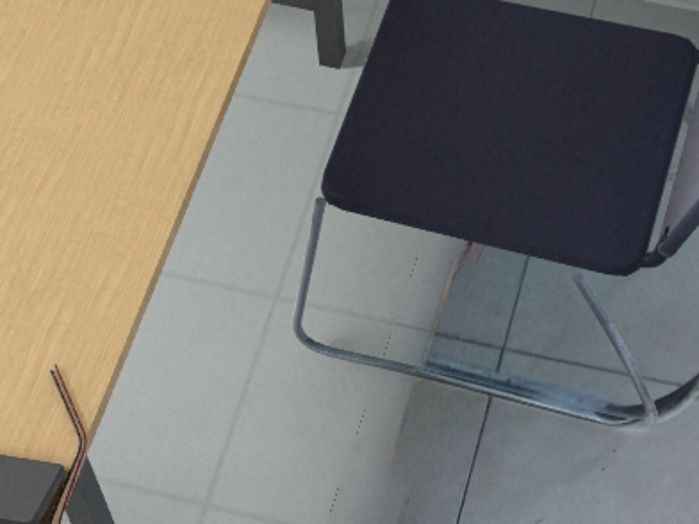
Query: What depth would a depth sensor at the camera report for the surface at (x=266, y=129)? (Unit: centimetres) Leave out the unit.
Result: 321
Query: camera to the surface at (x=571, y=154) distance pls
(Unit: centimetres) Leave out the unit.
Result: 264
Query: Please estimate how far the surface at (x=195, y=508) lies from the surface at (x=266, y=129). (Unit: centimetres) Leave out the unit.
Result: 75
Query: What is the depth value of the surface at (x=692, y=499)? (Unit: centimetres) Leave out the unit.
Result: 280
